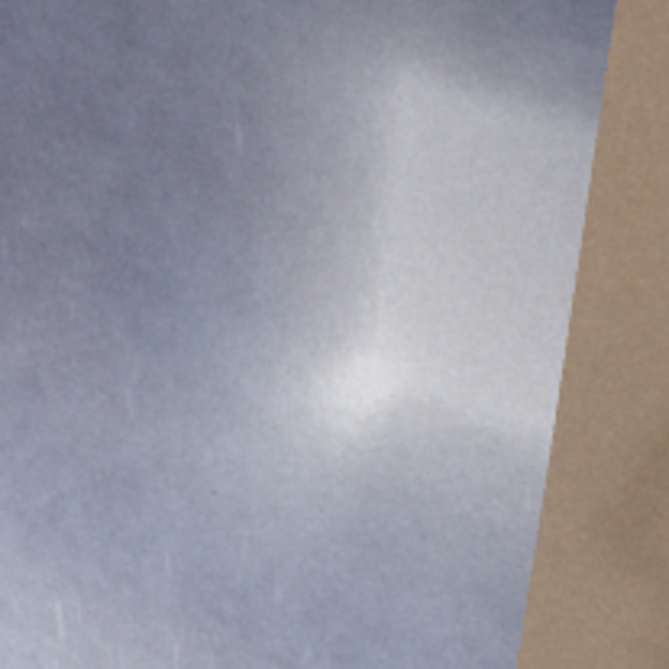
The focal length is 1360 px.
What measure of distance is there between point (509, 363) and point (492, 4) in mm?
398

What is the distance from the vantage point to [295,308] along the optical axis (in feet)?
5.42

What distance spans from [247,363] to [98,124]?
341 mm

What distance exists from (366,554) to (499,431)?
30.8cm

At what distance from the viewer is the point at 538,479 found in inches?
61.57

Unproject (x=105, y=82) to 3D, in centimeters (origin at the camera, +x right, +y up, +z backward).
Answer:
(-26.8, 29.7, -165.8)

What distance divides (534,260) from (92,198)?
0.61m

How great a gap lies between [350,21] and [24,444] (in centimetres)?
91.9

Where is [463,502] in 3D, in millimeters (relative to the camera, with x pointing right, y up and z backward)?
(157, -204, -1641)

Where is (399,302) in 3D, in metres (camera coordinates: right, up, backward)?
(0.075, 0.037, -1.562)

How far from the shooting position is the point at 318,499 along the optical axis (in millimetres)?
1774

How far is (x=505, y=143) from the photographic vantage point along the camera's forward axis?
139.7 cm

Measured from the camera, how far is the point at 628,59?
0.35 meters

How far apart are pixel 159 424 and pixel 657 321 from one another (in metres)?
1.54

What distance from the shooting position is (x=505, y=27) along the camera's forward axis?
1341 millimetres

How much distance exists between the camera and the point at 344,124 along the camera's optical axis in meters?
1.50

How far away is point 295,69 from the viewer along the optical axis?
1500 mm

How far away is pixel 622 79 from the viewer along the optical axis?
0.35m
